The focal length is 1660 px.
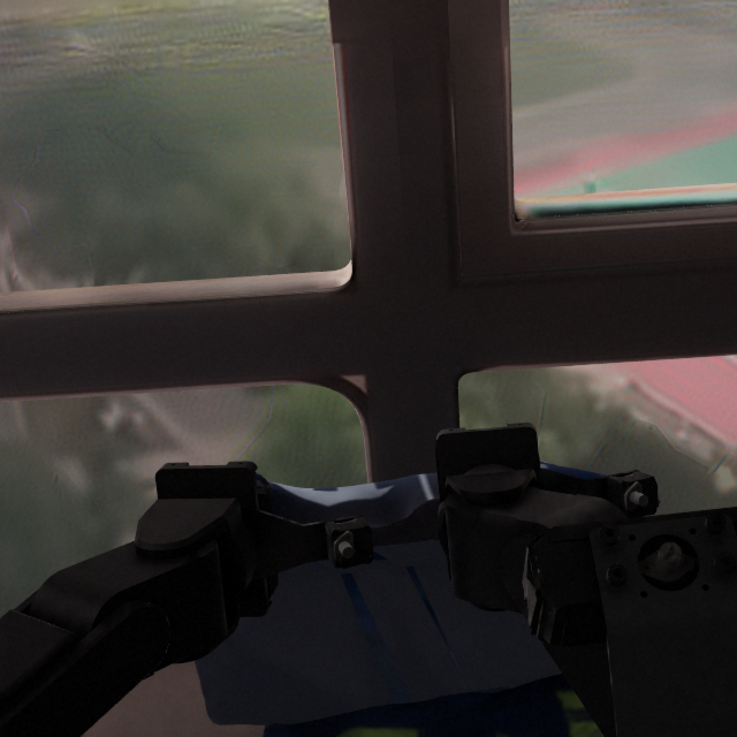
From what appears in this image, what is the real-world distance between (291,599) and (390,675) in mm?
138

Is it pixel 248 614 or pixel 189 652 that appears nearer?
pixel 189 652

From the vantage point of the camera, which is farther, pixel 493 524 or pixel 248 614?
pixel 248 614

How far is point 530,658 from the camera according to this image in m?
1.36

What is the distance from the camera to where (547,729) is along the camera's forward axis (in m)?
1.32

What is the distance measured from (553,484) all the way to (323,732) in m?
0.38

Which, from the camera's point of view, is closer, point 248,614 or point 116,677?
point 116,677

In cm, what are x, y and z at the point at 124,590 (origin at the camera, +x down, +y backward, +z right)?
(12.4, -92.5, -13.6)

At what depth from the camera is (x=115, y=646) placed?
91.0 centimetres

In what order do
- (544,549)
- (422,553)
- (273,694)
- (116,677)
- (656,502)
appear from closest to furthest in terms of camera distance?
1. (544,549)
2. (116,677)
3. (656,502)
4. (422,553)
5. (273,694)

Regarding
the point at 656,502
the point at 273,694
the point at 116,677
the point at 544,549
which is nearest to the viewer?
the point at 544,549

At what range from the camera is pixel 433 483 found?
1.18 m

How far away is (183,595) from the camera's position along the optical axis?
0.96 metres

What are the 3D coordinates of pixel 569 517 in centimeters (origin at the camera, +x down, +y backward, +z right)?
(8.5, -94.6, 11.5)

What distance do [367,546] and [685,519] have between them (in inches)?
19.00

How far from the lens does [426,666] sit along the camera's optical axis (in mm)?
1339

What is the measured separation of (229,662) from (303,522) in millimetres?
190

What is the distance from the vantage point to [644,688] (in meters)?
0.55

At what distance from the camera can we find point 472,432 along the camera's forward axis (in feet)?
3.52

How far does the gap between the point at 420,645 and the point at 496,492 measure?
38.3 cm

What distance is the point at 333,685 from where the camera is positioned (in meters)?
1.33

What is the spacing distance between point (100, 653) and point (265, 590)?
18.3cm

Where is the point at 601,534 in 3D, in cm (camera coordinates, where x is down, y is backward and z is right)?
(5.7, -56.7, 8.0)
